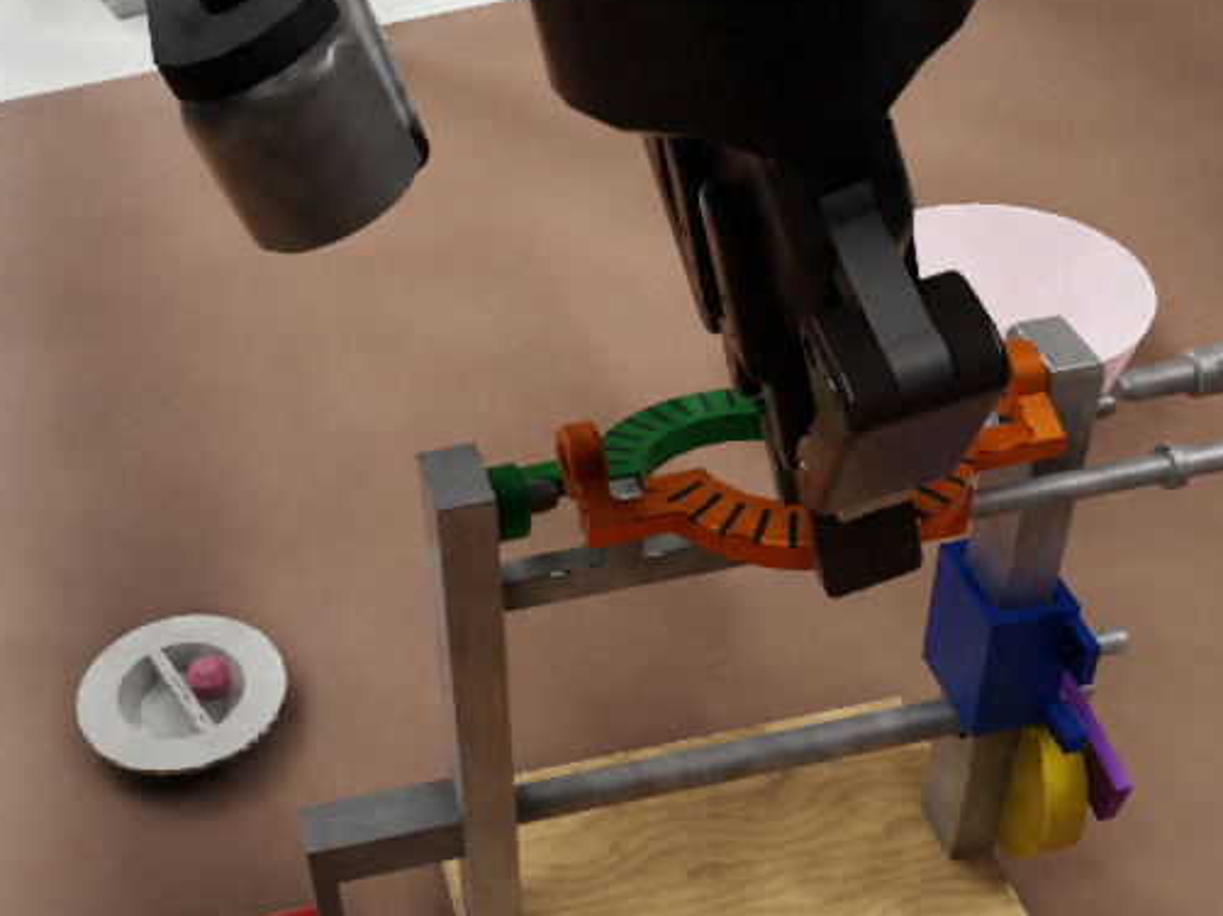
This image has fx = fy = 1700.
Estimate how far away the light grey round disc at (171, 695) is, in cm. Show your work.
Real size ≈ 7.4 cm
Edge pixels: (77, 695), (285, 695)
Size in the image = 285 − 77 = 208 px
Depth = focal length × real size ÷ size in the image = 1700 × 7.4 ÷ 208 = 60.5 cm
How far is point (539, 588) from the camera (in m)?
0.413
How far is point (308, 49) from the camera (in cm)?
22.9
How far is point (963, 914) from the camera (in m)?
0.493
